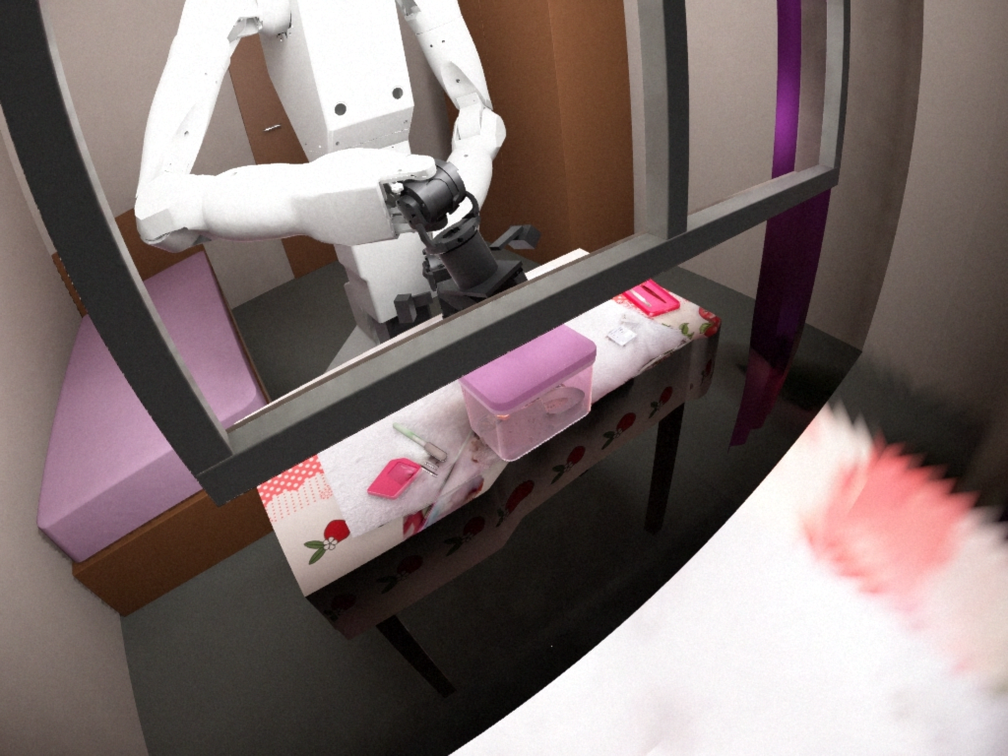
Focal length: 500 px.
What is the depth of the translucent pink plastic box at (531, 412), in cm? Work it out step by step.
Actual size ~ 17.7 cm
Opposite edges: (469, 423), (590, 403)
Size in pixels = sqrt((590 - 469)**2 + (423 - 403)**2) = 123 px
Depth = focal length * actual size / size in pixels = 500 * 17.7 / 123 = 72.0 cm
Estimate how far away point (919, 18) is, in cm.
92.1
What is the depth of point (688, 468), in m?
1.507
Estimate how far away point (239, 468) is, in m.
0.318
